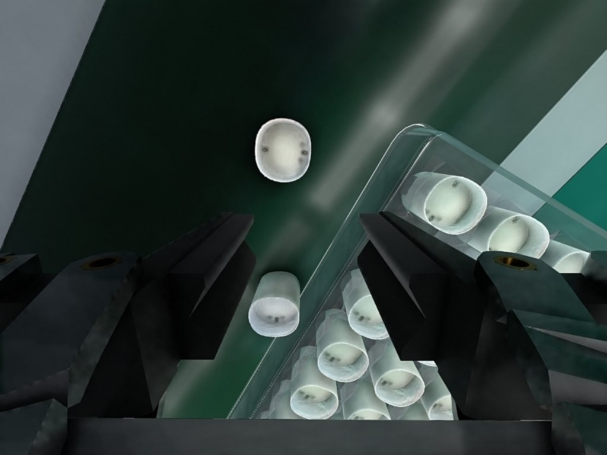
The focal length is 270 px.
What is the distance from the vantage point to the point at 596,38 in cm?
14.5

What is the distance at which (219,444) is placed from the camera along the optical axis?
2.2cm

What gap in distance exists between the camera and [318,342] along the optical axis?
6.61 inches

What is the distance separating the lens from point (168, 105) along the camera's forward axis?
157 millimetres

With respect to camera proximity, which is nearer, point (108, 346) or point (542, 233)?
point (108, 346)

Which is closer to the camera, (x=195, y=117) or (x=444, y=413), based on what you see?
(x=195, y=117)

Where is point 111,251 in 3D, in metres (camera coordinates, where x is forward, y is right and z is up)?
(0.184, -0.133, -0.017)

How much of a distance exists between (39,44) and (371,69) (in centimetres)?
18.5

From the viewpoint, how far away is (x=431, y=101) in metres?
0.155

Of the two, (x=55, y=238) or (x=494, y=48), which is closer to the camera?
(x=494, y=48)

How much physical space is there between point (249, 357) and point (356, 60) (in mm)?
217

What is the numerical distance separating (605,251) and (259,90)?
15.7 centimetres

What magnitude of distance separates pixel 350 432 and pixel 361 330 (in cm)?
14.3

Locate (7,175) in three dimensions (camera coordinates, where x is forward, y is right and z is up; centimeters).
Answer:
(16.9, -18.8, 3.3)

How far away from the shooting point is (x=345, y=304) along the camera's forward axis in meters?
0.159

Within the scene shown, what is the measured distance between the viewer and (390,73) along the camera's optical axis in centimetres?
15.1

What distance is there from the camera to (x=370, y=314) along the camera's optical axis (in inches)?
6.39

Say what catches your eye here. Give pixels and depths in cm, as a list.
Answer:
- white casing (293,146): 14.1 cm
